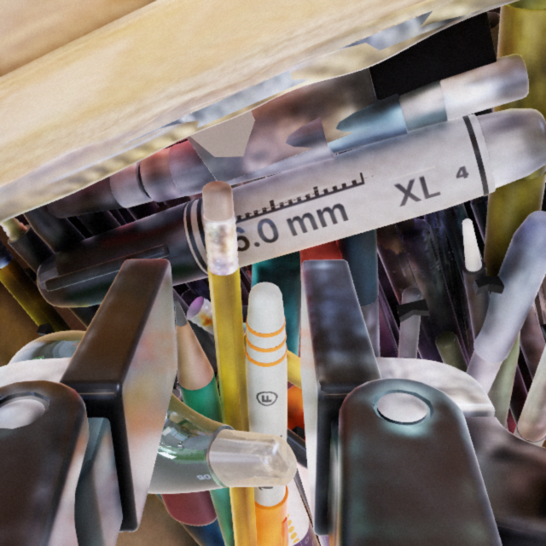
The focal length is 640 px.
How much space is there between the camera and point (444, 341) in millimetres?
216

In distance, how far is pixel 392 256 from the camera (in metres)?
0.202

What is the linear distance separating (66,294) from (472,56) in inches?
4.69

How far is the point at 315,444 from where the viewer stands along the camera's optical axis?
72 millimetres

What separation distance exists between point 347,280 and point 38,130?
0.265 feet

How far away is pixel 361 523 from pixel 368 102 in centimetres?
11.6

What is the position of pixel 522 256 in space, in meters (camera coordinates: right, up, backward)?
(0.064, 0.004, -0.164)

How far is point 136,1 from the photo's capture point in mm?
189

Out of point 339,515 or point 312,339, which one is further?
point 312,339

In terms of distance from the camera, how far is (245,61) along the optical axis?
0.109 m

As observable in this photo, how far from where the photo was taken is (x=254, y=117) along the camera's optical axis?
0.150 m

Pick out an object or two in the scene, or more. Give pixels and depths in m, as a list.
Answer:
- marker [268, 415]: 0.171 m
- grey pen [523, 276]: 0.168 m
- long yellow pencil [227, 270]: 0.144 m

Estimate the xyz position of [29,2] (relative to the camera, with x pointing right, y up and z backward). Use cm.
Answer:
(-7.2, 8.0, -18.8)

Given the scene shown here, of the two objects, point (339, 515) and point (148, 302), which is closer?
point (339, 515)

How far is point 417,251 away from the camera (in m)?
0.200

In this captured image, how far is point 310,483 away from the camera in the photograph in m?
0.080

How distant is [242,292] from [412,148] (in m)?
0.089

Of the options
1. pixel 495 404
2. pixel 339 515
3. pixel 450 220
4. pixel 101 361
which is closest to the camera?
pixel 339 515
